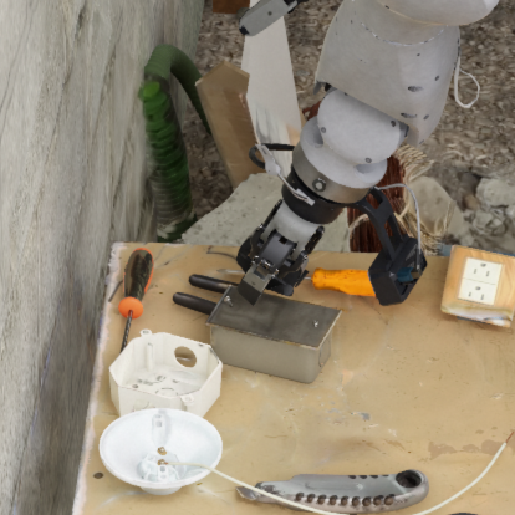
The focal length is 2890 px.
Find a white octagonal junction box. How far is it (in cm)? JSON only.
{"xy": [154, 361], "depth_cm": 263.5}
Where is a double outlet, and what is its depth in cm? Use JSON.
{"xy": [473, 278], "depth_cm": 271.8}
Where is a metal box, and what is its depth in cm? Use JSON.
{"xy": [280, 353], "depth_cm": 261.1}
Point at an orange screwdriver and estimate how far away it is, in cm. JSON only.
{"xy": [361, 286], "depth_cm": 272.8}
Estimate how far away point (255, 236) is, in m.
2.558
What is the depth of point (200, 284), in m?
2.737
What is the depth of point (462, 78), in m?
4.490
